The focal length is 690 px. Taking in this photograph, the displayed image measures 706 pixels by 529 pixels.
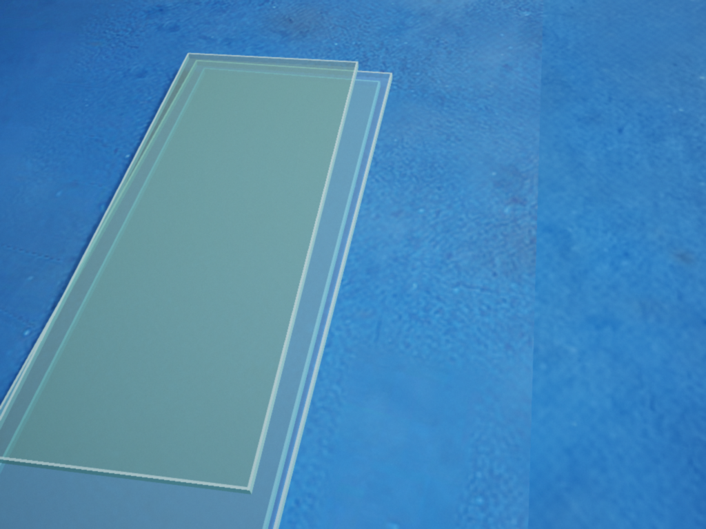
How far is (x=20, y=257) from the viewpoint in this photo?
41.4 cm

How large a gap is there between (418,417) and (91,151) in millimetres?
293

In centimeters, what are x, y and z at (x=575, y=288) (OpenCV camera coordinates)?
(12.2, 1.3, 37.9)

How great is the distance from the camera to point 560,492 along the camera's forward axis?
310 mm

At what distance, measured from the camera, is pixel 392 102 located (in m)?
0.488

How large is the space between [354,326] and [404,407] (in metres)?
0.054

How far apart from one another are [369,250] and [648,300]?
15.6 cm

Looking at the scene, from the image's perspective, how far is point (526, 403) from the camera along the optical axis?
338 mm

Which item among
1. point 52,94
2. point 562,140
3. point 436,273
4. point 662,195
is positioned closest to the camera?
point 436,273

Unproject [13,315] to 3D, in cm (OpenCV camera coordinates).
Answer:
(-19.1, 2.8, 38.7)

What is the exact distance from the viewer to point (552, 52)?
51.5cm

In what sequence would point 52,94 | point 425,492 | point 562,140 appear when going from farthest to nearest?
point 52,94 > point 562,140 > point 425,492

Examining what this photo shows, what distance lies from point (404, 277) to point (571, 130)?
6.59 inches

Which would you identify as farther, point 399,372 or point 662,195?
point 662,195

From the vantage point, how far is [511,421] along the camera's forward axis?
33.2 cm

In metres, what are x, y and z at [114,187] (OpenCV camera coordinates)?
(-0.155, -0.050, 0.447)

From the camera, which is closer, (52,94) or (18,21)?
(52,94)

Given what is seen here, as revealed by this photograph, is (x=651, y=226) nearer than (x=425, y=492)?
No

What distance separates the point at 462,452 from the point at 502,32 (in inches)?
13.71

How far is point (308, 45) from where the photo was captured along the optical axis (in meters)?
0.536

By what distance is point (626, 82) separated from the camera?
0.489m

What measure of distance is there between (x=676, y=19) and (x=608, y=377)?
334 mm

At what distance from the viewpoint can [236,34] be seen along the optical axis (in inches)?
21.71
